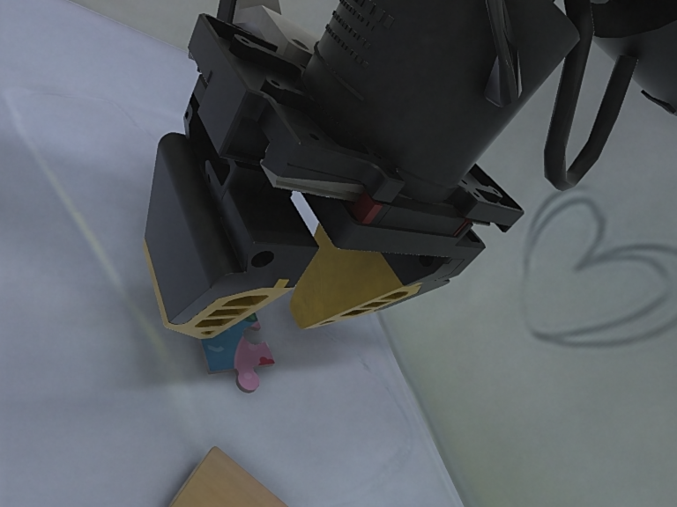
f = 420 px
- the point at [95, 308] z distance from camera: 157 millimeters.
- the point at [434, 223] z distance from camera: 120 millimeters.
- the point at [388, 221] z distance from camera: 108 millimeters.
